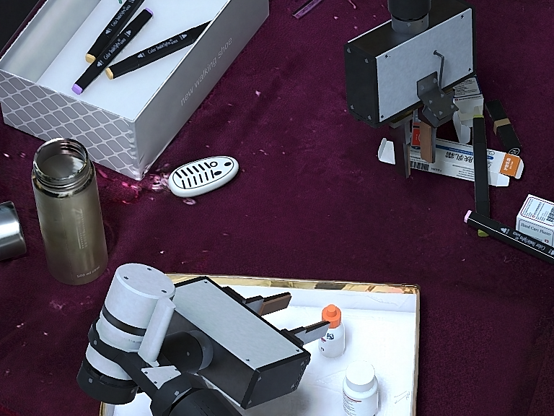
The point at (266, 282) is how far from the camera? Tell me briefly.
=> Around 2.35m.
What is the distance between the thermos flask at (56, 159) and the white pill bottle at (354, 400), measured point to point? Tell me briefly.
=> ~0.40m
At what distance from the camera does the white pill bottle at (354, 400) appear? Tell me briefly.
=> About 2.25m from the camera.
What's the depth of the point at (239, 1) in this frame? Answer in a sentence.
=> It's roughly 2.54m from the lens.
